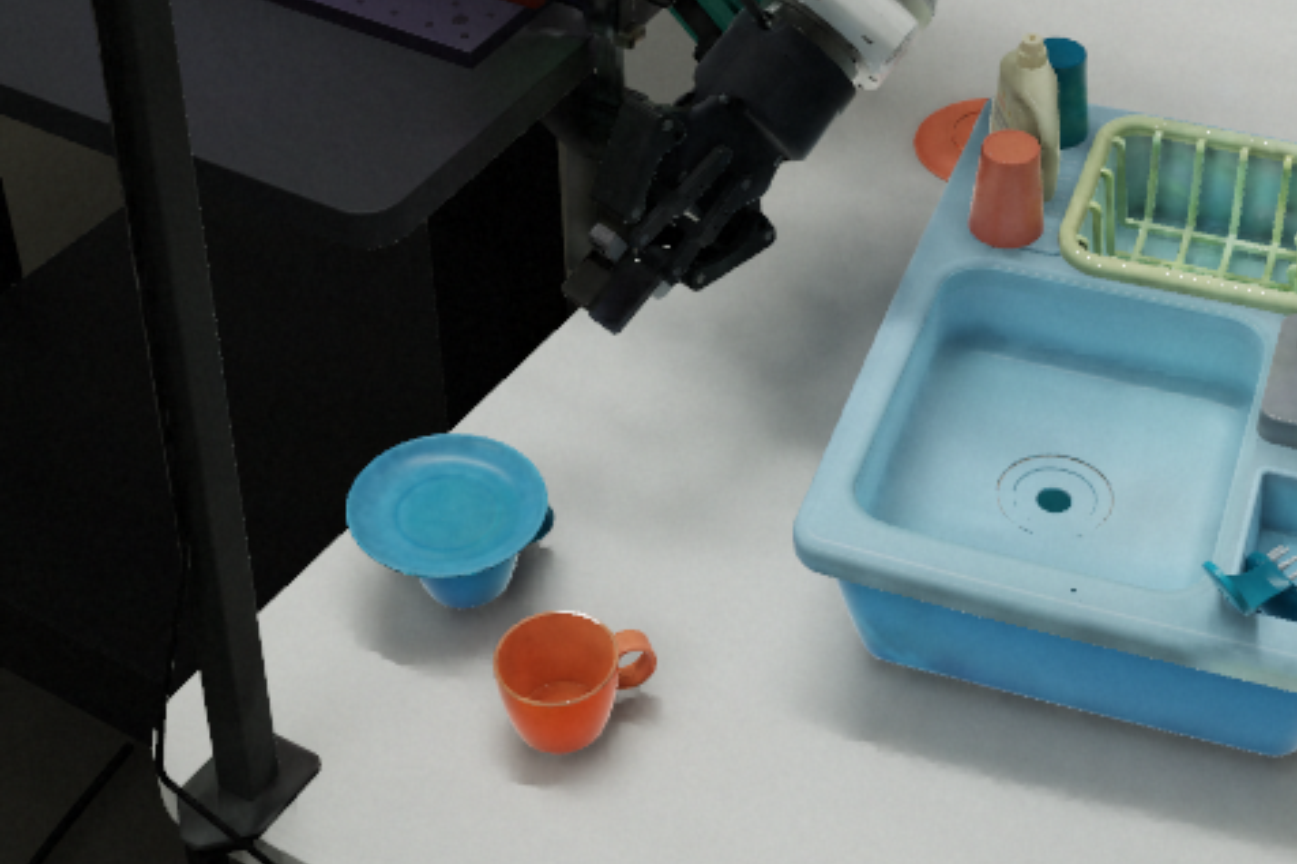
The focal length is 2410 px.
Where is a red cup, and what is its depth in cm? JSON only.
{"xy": [1017, 170], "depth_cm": 126.2}
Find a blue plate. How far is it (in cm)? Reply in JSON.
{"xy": [459, 516], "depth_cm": 119.6}
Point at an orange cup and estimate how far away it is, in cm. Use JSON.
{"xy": [562, 685], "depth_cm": 116.1}
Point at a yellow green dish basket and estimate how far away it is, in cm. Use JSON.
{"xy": [1072, 252], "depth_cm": 127.7}
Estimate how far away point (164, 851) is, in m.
1.868
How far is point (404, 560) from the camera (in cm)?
117.0
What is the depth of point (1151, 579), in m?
1.175
